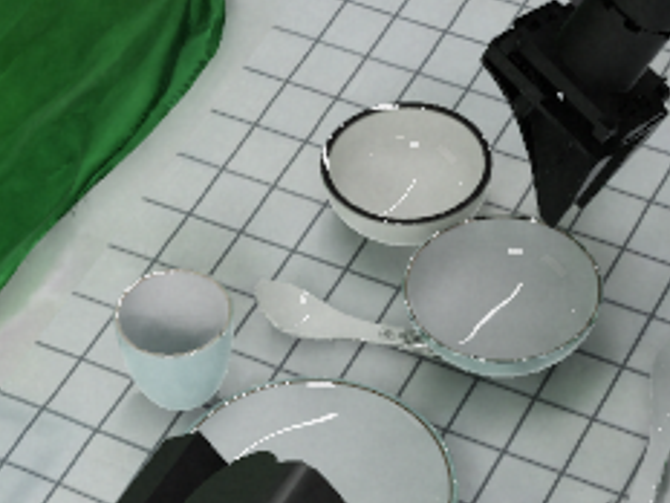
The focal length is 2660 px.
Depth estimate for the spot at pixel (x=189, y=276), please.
1.66 meters
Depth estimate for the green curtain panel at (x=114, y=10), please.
1.77 meters
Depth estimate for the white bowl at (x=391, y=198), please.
1.79 meters
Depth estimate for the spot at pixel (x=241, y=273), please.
1.76 meters
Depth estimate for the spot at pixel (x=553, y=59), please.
1.63 meters
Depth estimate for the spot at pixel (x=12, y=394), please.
1.69 meters
